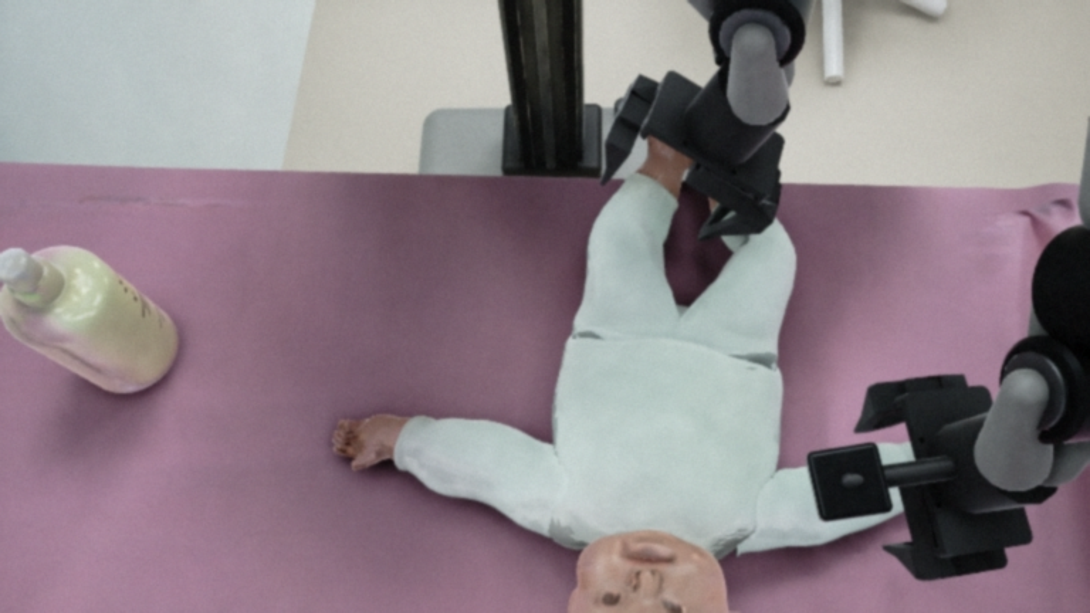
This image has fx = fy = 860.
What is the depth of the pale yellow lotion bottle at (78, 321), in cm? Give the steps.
True size: about 8.2 cm
Opposite edges: (56, 361), (110, 266)
Apparent size = sqrt((110 - 56)^2 + (361 - 266)^2) = 109 px
Depth = focal length * true size / apparent size = 860 * 8.2 / 109 = 64.7 cm
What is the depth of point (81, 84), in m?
1.04
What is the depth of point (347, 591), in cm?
66.1
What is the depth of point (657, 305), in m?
0.67
